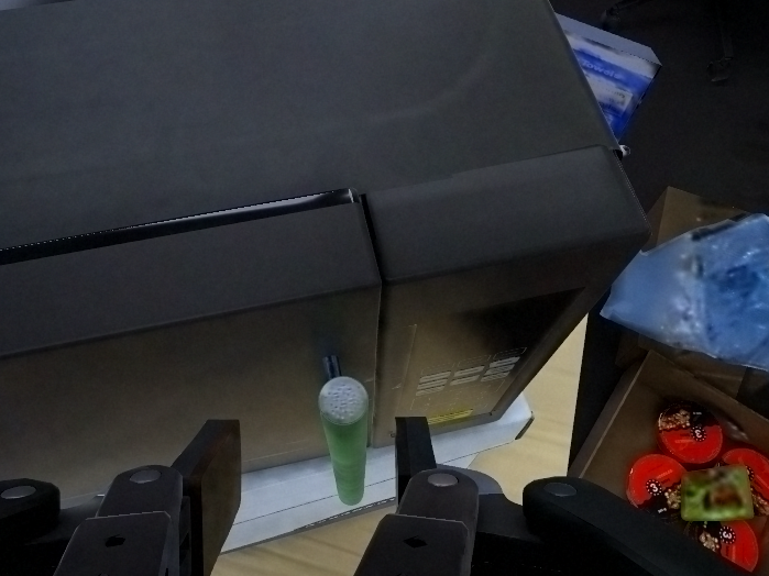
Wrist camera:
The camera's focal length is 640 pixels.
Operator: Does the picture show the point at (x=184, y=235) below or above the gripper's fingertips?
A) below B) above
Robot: B
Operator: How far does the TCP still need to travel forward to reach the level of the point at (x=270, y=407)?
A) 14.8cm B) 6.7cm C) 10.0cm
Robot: C
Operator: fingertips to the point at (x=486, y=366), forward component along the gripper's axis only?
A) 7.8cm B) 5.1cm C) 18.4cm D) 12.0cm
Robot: D
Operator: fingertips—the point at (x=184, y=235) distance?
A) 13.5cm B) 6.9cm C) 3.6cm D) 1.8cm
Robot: B
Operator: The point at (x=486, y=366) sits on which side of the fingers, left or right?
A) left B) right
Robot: B
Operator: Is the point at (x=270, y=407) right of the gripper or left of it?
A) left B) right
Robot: A
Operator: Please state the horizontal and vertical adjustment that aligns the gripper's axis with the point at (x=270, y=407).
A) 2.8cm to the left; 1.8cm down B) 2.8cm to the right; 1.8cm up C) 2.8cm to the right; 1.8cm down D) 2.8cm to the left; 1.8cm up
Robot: A
